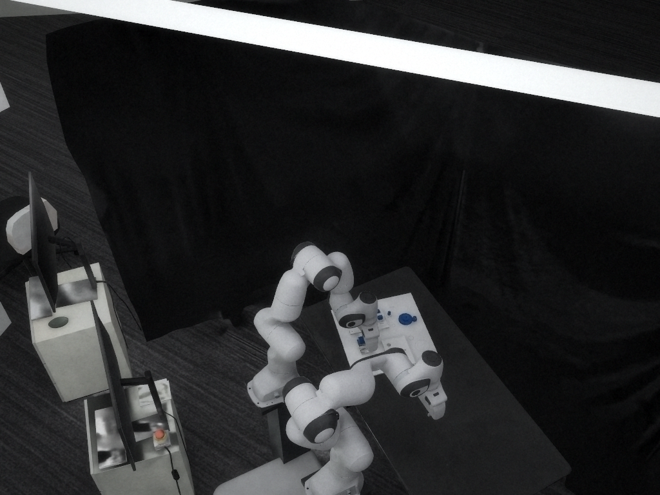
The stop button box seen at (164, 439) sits 10.1 feet from the camera.
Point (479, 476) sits 9.1 feet from the camera.
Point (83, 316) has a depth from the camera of 11.7 feet.
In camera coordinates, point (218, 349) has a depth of 13.4 feet.
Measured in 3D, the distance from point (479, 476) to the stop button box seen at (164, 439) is 4.3 feet.
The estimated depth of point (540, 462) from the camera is 9.2 feet.
